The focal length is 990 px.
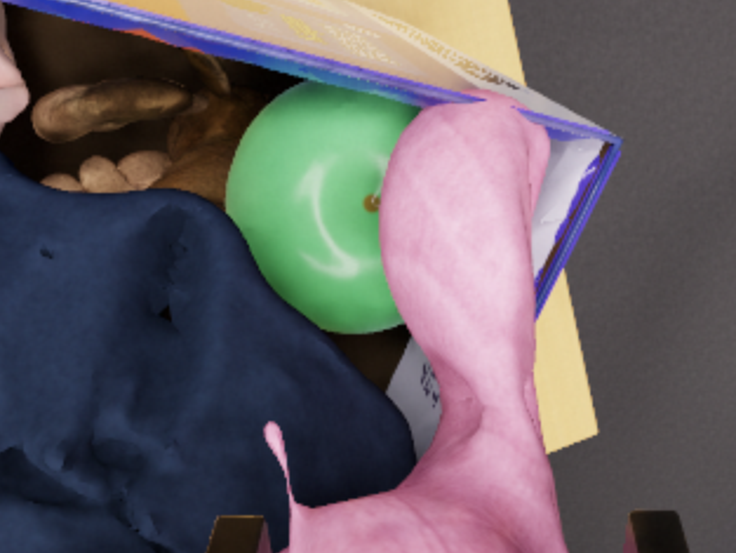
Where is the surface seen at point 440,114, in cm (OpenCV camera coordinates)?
(1.9, -4.1, 25.3)

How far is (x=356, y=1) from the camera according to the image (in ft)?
1.530

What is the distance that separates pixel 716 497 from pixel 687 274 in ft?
1.514

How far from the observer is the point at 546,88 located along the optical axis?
130.5 cm

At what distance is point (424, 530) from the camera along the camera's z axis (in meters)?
0.193

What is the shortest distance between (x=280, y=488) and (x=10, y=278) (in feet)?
0.258

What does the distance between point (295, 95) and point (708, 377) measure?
4.635 ft

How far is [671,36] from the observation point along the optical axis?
1.310m

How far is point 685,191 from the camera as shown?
4.629ft

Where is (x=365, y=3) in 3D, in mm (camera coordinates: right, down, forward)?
(0, -125, 467)

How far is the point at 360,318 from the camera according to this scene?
29.0 centimetres

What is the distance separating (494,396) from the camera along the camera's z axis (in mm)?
230

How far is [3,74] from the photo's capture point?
0.325 m

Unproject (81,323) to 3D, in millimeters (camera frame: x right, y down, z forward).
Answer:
(-64, 11, 230)

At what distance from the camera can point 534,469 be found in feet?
0.745
